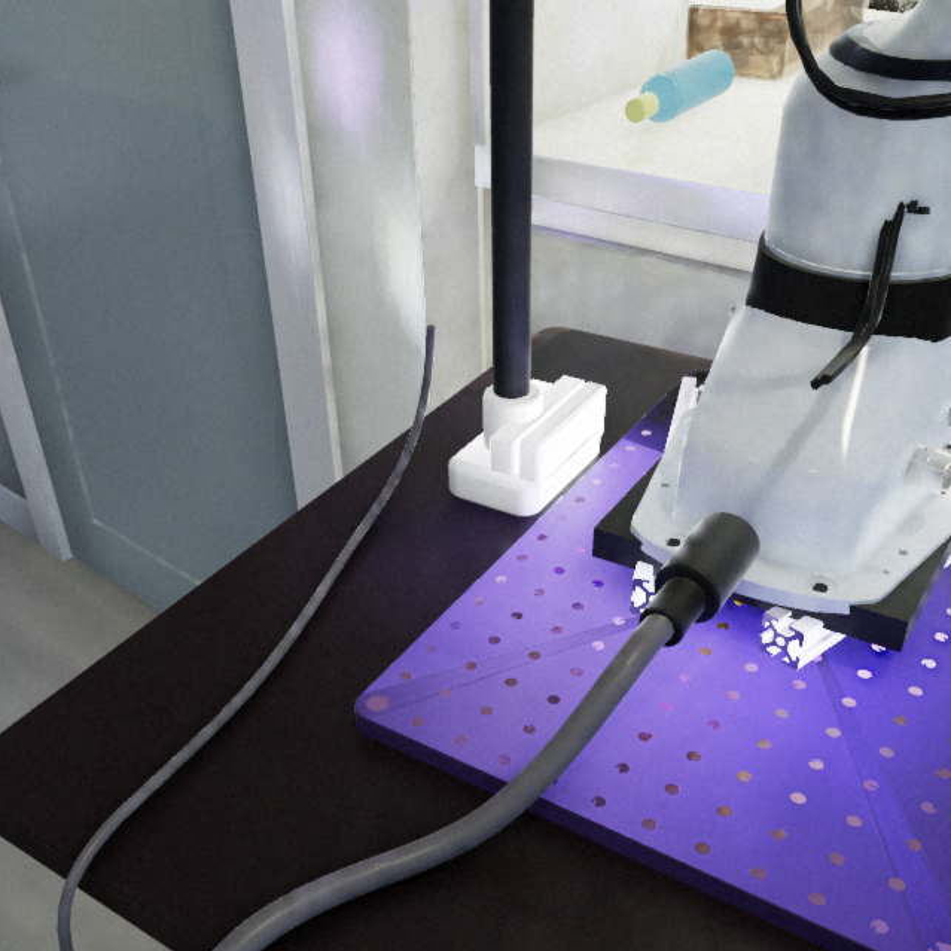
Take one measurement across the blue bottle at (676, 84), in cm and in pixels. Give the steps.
Real span ≈ 4.6 cm
Endpoints: (669, 68), (689, 110)
Apparent span = sqrt((689 - 669)^2 + (110 - 68)^2) = 47 px
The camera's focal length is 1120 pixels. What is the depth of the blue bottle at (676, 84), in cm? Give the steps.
Distance from the camera = focal length * real span / apparent span = 1120 * 4.6 / 47 = 109.6 cm
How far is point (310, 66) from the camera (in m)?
1.132
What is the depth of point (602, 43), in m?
1.203
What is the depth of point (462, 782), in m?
0.556
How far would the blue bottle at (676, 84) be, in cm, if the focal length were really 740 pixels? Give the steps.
Distance from the camera = focal length * real span / apparent span = 740 * 4.6 / 47 = 72.4 cm
